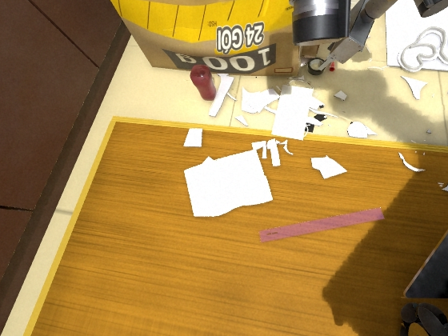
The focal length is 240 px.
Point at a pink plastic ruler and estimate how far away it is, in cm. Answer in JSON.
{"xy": [349, 220], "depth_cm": 60.3}
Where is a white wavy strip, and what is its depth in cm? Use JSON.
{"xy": [406, 57], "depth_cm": 75.2}
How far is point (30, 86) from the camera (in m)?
0.568
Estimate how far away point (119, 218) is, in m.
0.663
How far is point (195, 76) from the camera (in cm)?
66.6
